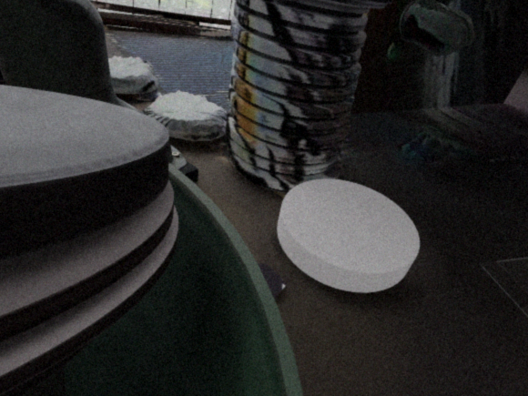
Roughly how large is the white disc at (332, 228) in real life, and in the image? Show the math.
True size ≈ 20.4 cm
Endpoints: (282, 203), (409, 267)
Size in pixels = √((409 - 282)² + (267 - 203)²) = 142 px
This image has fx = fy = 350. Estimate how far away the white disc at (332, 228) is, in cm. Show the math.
Depth = focal length × true size / size in pixels = 350 × 20.4 / 142 = 50.3 cm
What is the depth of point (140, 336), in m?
0.293
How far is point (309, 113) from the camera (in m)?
0.549
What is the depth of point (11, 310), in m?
0.077
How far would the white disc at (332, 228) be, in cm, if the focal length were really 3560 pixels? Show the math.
Depth = focal length × true size / size in pixels = 3560 × 20.4 / 142 = 511.4 cm
